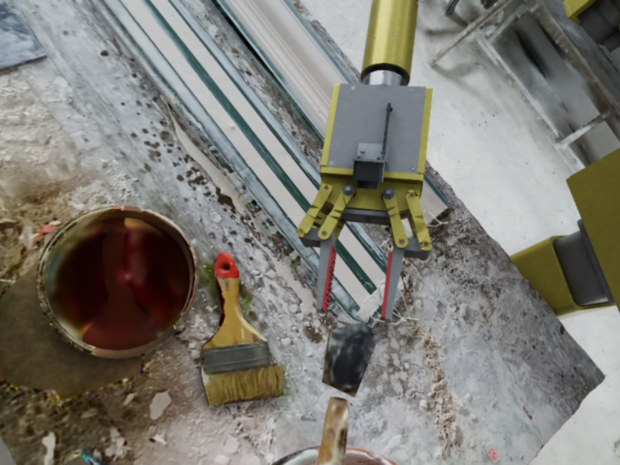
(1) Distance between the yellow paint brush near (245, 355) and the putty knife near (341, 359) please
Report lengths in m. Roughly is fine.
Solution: roughly 0.23 m
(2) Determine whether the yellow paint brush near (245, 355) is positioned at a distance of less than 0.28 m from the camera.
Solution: no
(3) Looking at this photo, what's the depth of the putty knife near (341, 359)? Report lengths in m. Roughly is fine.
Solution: roughly 0.45 m
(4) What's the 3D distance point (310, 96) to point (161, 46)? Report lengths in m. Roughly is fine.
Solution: roughly 0.26 m
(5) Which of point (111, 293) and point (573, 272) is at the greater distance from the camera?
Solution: point (573, 272)
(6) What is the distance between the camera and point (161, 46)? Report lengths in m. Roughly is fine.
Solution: roughly 0.77 m
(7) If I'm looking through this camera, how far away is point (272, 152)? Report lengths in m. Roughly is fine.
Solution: roughly 0.77 m
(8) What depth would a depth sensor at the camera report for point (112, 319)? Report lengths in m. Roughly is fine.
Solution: roughly 0.59 m
